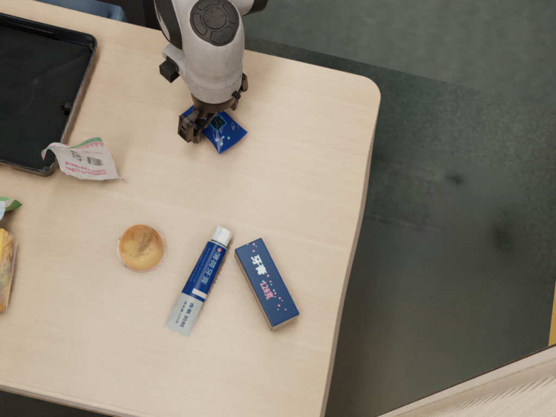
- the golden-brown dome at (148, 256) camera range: 130 cm
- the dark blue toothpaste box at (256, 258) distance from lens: 131 cm
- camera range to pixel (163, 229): 136 cm
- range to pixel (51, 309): 130 cm
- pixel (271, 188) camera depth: 140 cm
